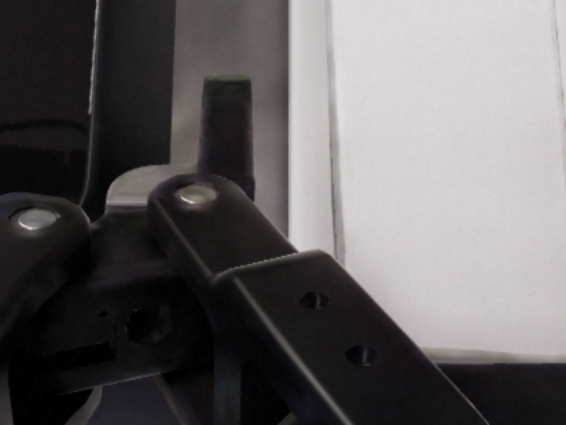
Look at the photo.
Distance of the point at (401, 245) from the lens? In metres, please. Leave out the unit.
0.157
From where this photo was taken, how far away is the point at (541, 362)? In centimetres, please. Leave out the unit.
10.3
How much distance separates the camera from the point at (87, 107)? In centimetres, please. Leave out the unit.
15.7
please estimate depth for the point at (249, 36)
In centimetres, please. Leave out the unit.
23.6
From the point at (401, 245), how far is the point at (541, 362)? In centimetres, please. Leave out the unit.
5.5
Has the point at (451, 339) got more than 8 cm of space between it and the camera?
Yes.
